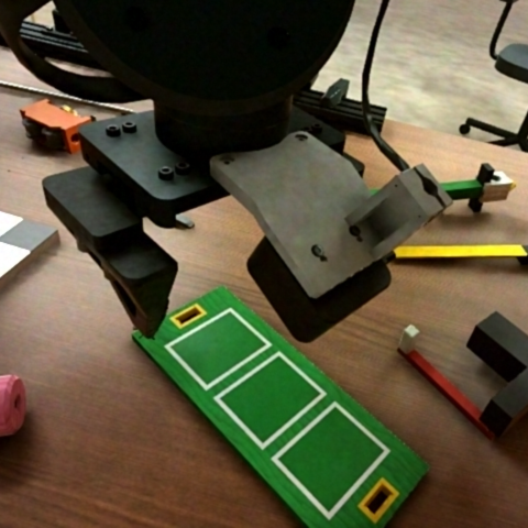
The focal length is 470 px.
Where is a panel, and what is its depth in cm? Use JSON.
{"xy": [332, 452], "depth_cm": 26.6}
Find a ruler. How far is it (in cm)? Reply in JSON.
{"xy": [524, 259], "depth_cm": 43.8}
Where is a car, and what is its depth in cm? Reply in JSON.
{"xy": [63, 128], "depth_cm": 44.1}
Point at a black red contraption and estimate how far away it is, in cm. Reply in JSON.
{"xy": [502, 351], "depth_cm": 31.1}
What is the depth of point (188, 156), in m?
0.185
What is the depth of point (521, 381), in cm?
29.1
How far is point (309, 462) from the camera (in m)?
0.259
